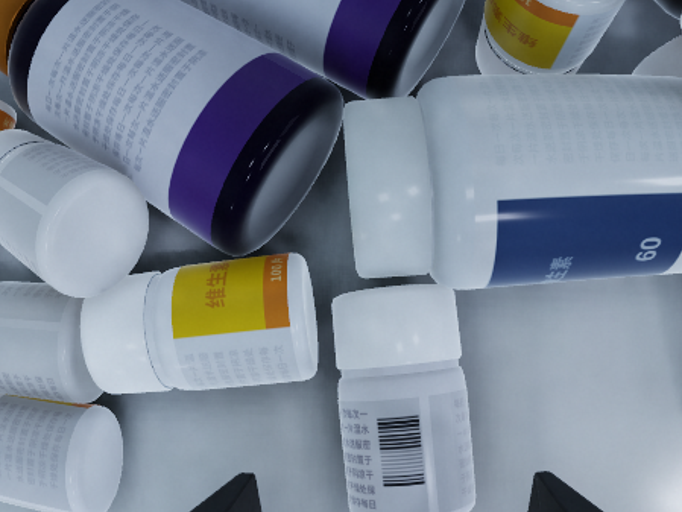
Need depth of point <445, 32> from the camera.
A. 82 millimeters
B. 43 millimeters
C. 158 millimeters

C

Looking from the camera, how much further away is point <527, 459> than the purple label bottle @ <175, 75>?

28 millimeters

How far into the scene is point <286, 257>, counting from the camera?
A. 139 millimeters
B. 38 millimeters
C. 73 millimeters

A

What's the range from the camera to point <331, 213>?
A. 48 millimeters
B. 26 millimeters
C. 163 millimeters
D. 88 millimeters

C

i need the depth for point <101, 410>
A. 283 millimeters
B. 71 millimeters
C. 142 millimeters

C

